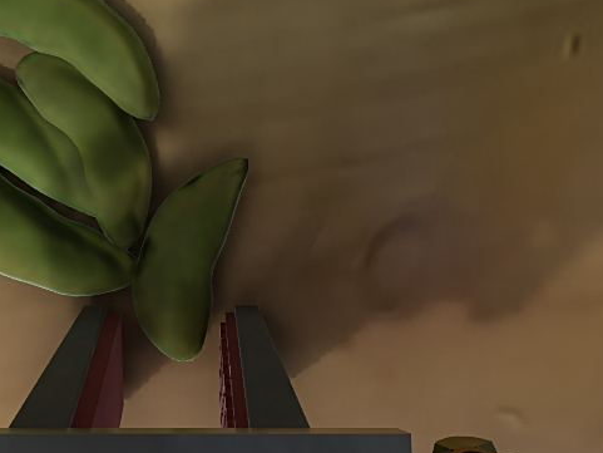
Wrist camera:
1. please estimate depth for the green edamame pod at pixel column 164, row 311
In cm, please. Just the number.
14.8
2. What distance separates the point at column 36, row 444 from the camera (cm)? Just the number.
2.8
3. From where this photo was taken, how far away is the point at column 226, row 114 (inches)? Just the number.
5.8
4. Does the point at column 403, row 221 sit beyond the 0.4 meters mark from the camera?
No.
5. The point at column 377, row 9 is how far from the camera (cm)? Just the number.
14.7
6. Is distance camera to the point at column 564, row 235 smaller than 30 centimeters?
Yes.
